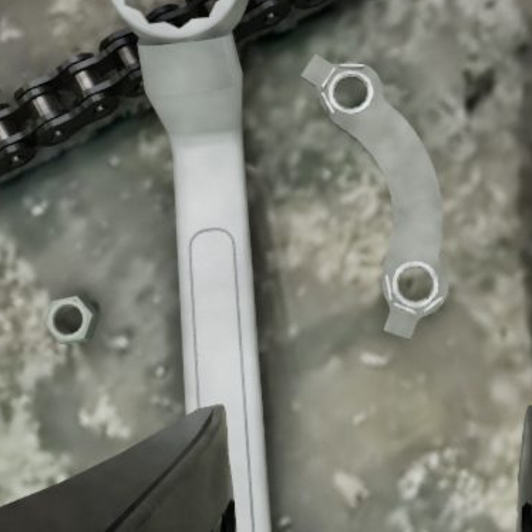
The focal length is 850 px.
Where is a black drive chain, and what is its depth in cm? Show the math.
Pixel: (46, 105)
Edge pixels: (27, 82), (63, 142)
Size in pixels = sqrt((63 - 27)^2 + (142 - 82)^2) = 70 px
True size: about 2.1 cm
Depth = focal length * true size / size in pixels = 850 * 2.1 / 70 = 25.5 cm
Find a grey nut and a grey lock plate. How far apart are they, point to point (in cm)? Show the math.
Grey nut: pixel (66, 303), depth: about 26.8 cm
Grey lock plate: pixel (400, 140), depth: about 27.4 cm
Offset across the image: about 11.8 cm
Depth offset = 27.4 - 26.8 = 0.6 cm
Distance = sqrt(offset across the image^2 + depth offset^2) = sqrt(11.8^2 + 0.6^2) = 11.8 cm
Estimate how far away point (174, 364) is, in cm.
27.3
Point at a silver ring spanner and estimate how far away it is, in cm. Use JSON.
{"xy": [215, 202], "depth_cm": 26.6}
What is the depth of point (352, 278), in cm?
27.2
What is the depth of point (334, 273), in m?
0.27
